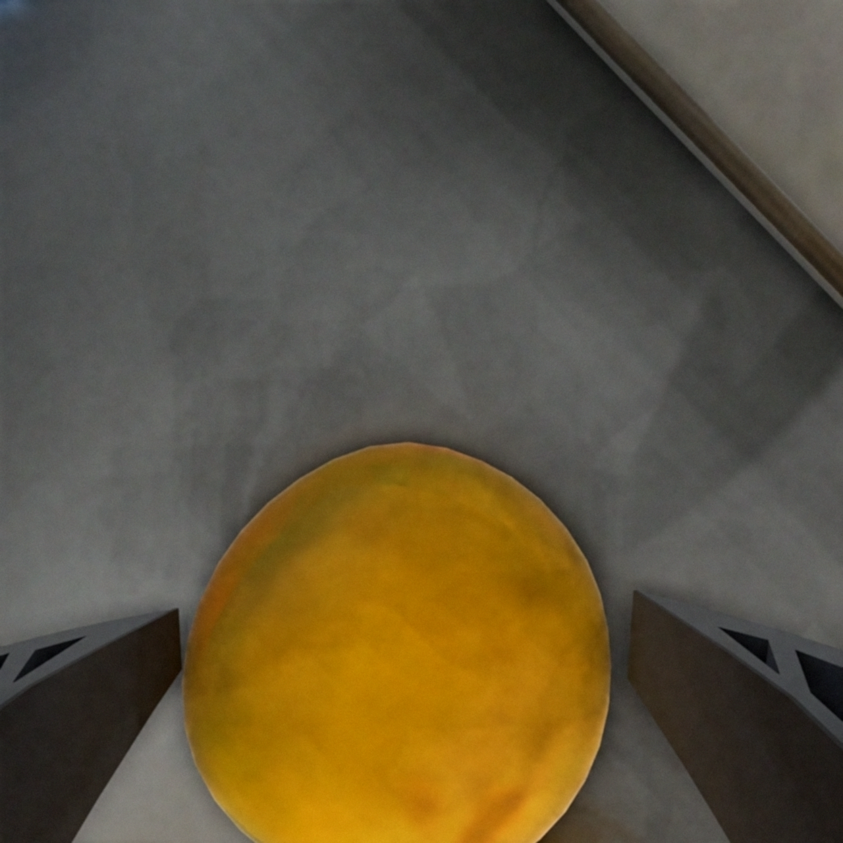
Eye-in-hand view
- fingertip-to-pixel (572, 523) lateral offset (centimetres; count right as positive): 3.2
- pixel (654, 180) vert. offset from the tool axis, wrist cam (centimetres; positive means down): -7.5
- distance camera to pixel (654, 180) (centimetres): 14.1
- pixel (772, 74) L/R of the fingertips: right
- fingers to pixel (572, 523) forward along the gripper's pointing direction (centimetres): 2.1
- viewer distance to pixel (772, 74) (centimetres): 13.9
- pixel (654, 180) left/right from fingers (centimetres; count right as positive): 4.8
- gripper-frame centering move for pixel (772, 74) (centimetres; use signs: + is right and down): 7.0, -9.4
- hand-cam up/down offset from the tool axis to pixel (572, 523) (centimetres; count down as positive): -1.2
